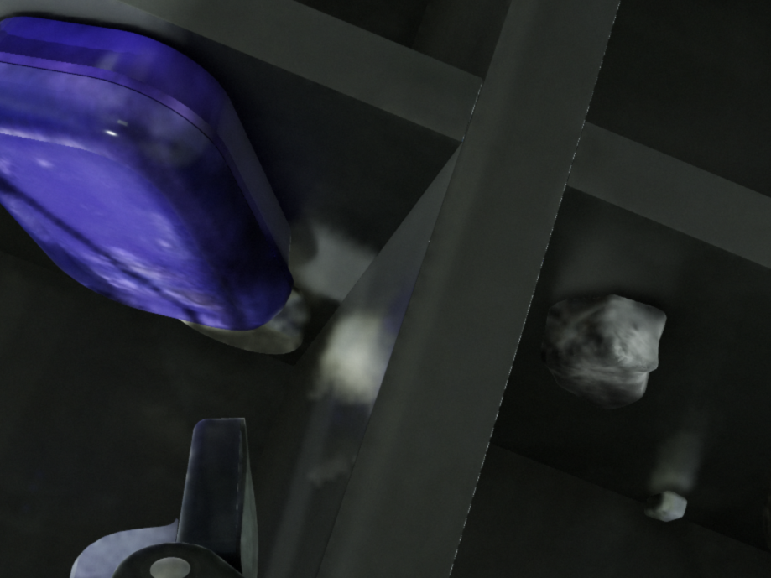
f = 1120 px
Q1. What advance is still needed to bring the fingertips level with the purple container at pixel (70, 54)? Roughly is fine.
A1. 9 cm

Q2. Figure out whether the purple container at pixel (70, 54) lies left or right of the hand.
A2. left

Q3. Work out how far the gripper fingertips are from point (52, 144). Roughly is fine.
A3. 12 cm

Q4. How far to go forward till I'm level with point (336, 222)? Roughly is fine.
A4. 14 cm

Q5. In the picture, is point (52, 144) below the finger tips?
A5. no

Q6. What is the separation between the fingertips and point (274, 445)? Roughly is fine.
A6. 21 cm

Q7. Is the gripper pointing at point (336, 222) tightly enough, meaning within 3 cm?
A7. yes

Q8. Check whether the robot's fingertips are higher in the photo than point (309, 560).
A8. yes

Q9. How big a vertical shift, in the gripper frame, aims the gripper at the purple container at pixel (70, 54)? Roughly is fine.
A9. 5 cm up

